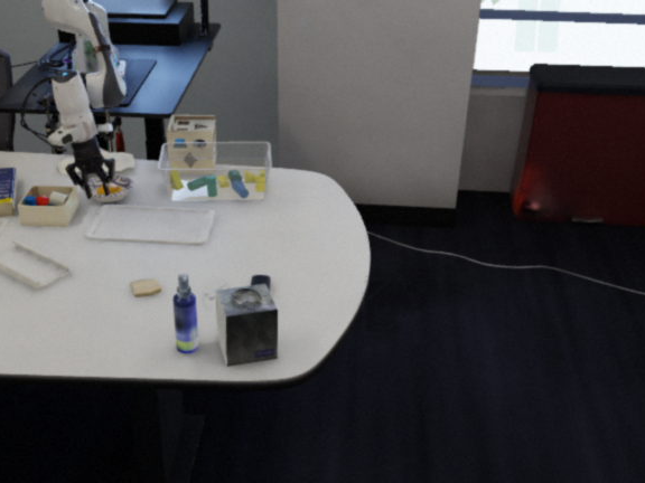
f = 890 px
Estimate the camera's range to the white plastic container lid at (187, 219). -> 250 cm.
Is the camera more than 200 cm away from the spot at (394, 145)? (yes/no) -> Yes.
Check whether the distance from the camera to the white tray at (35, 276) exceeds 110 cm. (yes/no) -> Yes.
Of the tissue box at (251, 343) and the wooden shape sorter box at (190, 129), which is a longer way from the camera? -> The wooden shape sorter box lies farther out.
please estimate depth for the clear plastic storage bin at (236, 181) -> 258 cm, roughly.
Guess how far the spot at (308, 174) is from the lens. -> Roughly 279 cm.
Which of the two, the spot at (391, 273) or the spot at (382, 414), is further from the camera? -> That would be the spot at (391, 273).
